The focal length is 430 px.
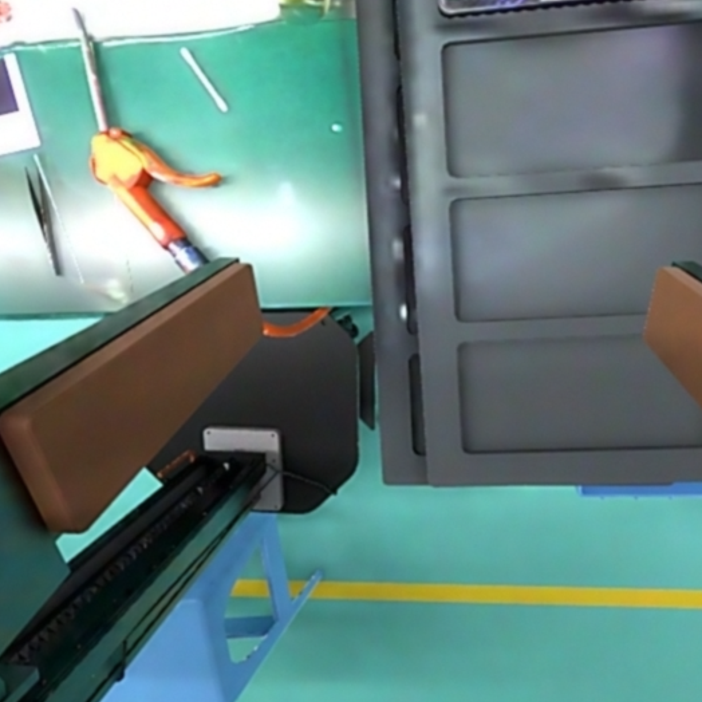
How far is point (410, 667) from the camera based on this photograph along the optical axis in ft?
4.967

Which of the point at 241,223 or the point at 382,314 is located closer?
the point at 382,314

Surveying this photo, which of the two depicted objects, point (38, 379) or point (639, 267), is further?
point (639, 267)

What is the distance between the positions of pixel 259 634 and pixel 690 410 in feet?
4.378

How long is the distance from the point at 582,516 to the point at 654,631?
1.468ft

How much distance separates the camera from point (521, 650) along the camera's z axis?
139.3cm

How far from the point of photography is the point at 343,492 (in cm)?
141.6

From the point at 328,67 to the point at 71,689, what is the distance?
0.720 m

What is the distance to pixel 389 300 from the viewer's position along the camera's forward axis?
317mm

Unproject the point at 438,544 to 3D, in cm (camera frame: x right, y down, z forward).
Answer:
(31.5, 58.1, 137.6)

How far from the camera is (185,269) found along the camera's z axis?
1.612ft

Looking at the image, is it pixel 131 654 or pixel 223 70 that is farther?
pixel 131 654

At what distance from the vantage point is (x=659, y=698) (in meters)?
1.309

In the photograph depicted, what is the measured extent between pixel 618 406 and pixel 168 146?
512 mm

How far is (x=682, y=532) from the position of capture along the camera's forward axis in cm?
115.6

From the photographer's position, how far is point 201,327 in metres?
0.070

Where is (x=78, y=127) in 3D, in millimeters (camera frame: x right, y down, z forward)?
(-281, -255, 513)
